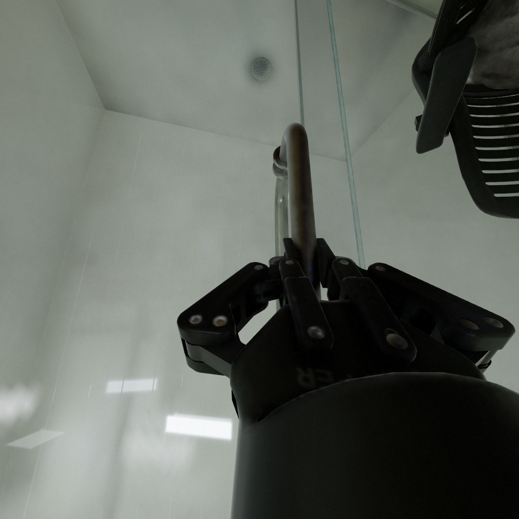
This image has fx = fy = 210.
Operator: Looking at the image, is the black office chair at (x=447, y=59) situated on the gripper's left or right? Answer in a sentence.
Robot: The black office chair at (x=447, y=59) lies to the gripper's right.
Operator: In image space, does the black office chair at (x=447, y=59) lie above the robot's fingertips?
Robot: Yes.
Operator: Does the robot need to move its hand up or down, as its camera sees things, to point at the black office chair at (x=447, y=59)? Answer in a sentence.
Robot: In the wrist camera image, pointing straight at the black office chair at (x=447, y=59) requires the gripper to move up.
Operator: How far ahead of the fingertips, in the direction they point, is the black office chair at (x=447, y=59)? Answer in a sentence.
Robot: The axial distance from the jaws to the black office chair at (x=447, y=59) is 30 cm.
